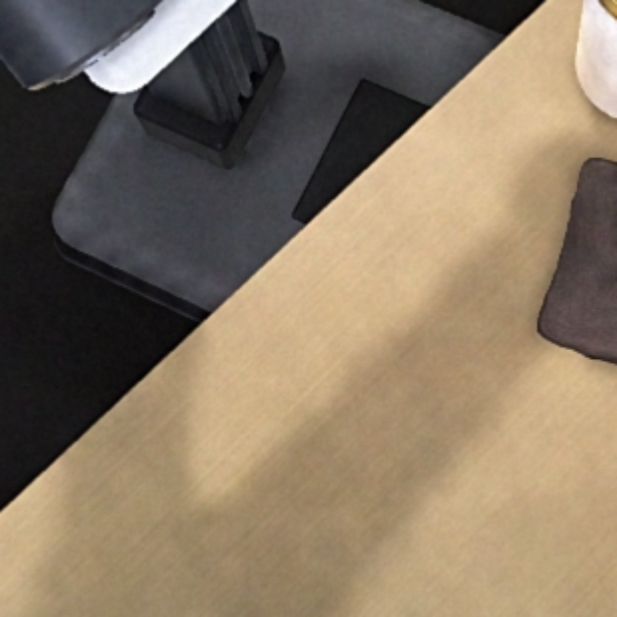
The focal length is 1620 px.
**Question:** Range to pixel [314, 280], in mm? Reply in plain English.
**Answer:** Approximately 1106 mm.

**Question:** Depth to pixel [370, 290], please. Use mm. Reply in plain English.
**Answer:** Maybe 1101 mm.

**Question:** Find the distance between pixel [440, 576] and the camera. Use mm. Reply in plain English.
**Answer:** Roughly 1052 mm.

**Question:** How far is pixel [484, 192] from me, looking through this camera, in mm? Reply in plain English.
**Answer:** Close to 1109 mm.

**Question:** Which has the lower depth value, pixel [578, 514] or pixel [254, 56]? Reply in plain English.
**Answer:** I'd say pixel [578, 514].

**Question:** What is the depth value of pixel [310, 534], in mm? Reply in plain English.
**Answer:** Roughly 1066 mm from the viewpoint.

